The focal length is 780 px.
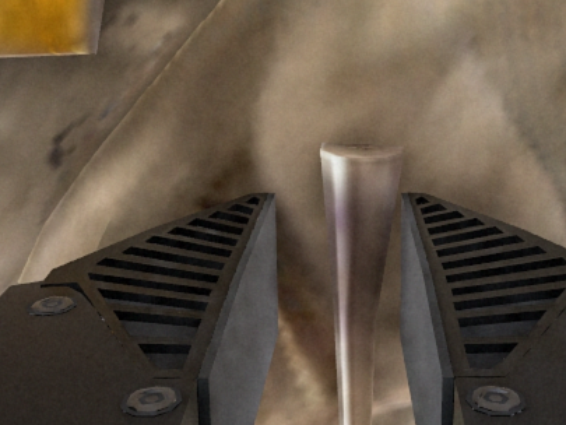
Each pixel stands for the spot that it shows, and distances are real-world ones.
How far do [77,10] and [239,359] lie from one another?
57mm

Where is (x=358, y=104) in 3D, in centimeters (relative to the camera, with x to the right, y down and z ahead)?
(1.3, -1.9, 13.4)

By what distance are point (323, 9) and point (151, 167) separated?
42 millimetres

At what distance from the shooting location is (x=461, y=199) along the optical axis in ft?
0.45

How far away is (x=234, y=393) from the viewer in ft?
0.32

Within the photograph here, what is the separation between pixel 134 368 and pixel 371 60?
0.232 ft

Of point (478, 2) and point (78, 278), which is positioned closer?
point (78, 278)

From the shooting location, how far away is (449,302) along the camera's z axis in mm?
93

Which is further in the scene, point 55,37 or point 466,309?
point 55,37

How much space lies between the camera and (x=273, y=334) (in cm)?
13.9

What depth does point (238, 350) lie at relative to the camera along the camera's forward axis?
100mm

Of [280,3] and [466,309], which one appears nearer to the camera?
[466,309]

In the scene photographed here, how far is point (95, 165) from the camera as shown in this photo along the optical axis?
149 millimetres

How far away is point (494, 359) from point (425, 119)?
2.40 inches

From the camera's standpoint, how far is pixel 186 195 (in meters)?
0.15

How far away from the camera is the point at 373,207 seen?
0.431ft

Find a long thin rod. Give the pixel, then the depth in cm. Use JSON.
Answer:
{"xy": [359, 171], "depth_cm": 12.8}

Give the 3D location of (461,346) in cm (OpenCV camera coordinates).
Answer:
(1.9, 1.4, 8.2)
